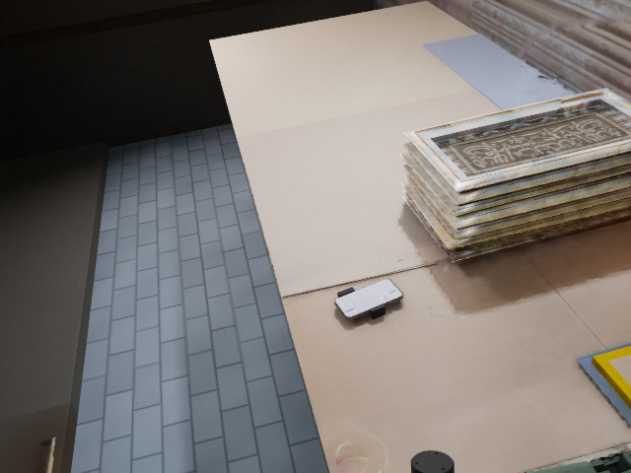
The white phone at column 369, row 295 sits 1.21 m from the camera.
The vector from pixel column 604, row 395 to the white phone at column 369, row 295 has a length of 0.46 m.
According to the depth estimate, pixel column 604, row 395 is 0.99 m from the camera.
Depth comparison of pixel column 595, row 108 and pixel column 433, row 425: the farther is pixel column 595, row 108.
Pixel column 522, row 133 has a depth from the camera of 1.35 m.
